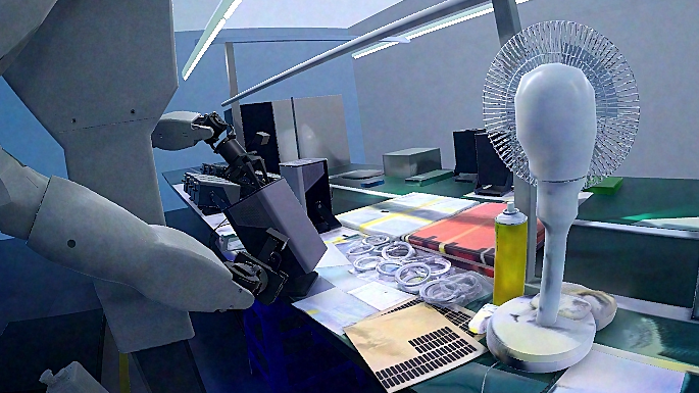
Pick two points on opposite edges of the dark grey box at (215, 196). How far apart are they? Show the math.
True span ≈ 17.5 cm
Opposite edges: (213, 214), (217, 181)
Span in pixels = √((217 − 213)² + (214 − 181)²) = 33 px
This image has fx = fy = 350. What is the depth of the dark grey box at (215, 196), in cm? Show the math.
Distance from the camera = focal length × true span ÷ span in pixels = 350 × 17.5 ÷ 33 = 185.6 cm
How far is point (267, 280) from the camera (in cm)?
63.1
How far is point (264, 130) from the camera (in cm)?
271.7
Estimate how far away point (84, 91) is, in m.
0.489
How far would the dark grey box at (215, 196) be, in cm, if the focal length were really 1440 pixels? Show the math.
Distance from the camera = focal length × true span ÷ span in pixels = 1440 × 17.5 ÷ 33 = 763.6 cm
